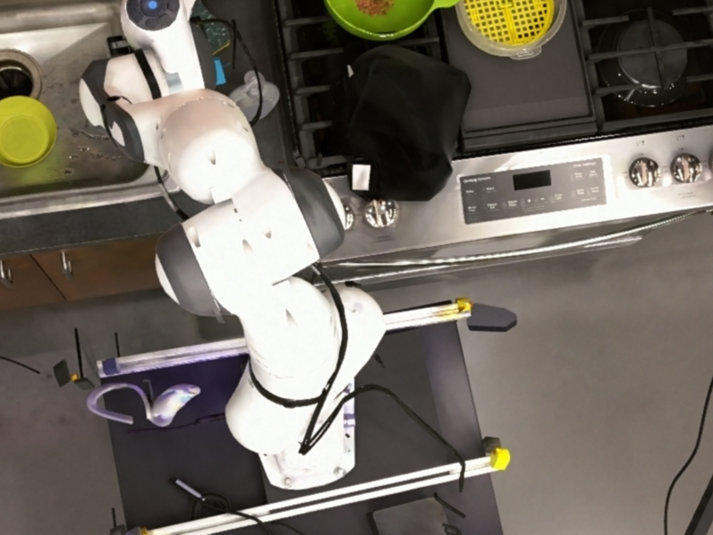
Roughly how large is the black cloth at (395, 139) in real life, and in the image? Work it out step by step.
Physical size ≈ 24.8 cm
Endpoints: (394, 44), (396, 201)
Size in the image = √((396 − 394)² + (201 − 44)²) = 157 px
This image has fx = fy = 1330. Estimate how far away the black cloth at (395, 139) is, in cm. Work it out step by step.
Distance = focal length × physical size / size in the image = 1330 × 24.8 / 157 = 210.1 cm
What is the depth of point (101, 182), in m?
2.30
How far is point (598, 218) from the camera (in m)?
2.22
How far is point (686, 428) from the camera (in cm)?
311.0
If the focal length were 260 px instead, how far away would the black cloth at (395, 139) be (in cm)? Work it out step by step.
Distance = focal length × physical size / size in the image = 260 × 24.8 / 157 = 41.1 cm
